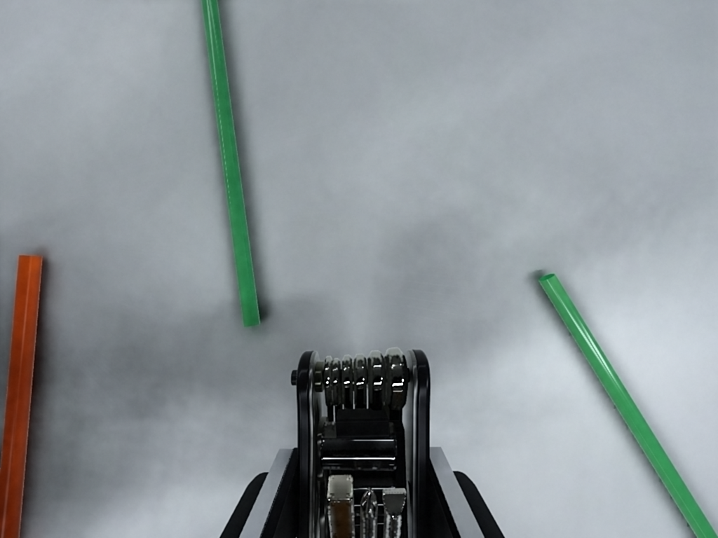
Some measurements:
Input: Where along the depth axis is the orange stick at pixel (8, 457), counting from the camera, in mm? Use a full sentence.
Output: The orange stick at pixel (8, 457) has a depth from the camera of 131 millimeters.
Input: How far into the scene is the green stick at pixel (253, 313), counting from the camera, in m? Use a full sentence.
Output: Along the camera's viewing axis, the green stick at pixel (253, 313) is 0.135 meters out.
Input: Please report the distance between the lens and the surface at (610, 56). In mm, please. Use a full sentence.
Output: Relative to the camera, the surface at (610, 56) sits at a depth of 148 millimeters.
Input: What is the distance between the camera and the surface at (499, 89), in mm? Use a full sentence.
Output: From where the picture was taken, the surface at (499, 89) is about 147 millimeters away.
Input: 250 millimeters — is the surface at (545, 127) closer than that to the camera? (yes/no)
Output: Yes.
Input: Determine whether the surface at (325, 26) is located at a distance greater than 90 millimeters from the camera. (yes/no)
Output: Yes.
